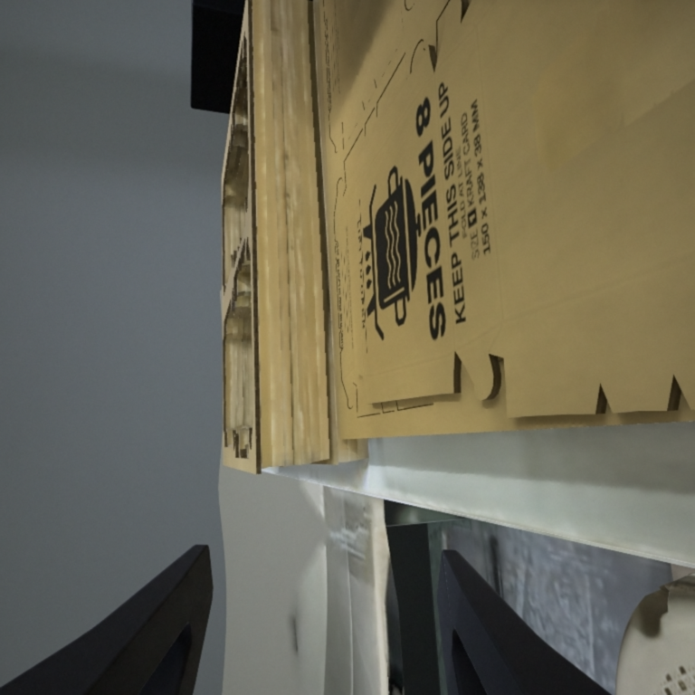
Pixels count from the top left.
In this image, the depth of point 464,410 is roughly 10 in.
The depth of point 398,261 is 13 in.
The real-world distance between point 464,410 and point 623,51 is approximately 6 in.
The estimated depth of point 539,277 from the camera is 8 in.
From point 398,261 to point 640,124 it is 7 in.
